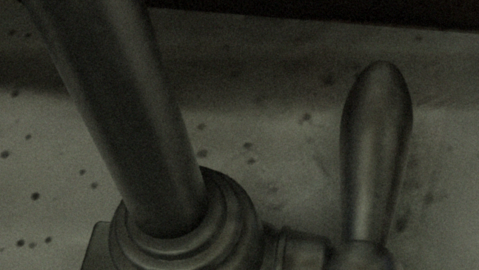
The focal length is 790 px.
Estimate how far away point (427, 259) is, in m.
0.27
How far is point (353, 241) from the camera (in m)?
0.21
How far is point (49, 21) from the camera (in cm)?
12.5
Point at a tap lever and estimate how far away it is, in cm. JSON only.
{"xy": [361, 264], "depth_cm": 20.6}
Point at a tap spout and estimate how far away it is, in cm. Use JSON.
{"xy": [95, 51], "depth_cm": 13.0}
